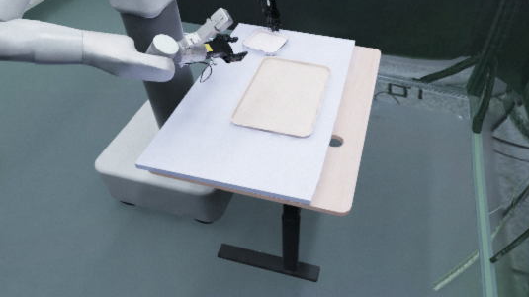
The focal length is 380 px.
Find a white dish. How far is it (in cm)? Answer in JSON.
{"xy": [259, 40], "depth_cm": 149.5}
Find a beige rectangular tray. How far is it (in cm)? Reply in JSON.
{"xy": [274, 99], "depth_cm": 124.0}
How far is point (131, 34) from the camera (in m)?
1.15
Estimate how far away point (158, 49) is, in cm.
86.8
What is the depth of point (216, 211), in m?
1.49
